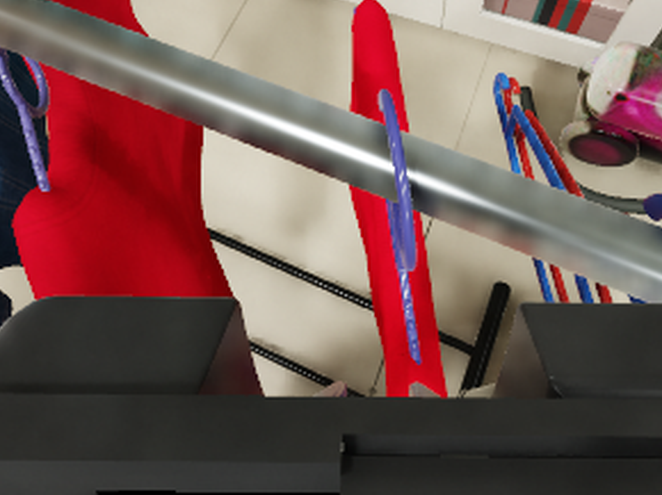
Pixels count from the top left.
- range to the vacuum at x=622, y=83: 93.4 cm.
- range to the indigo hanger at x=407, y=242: 17.8 cm.
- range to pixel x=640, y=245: 16.2 cm.
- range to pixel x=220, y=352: 5.1 cm.
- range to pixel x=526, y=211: 16.9 cm.
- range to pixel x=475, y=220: 17.5 cm.
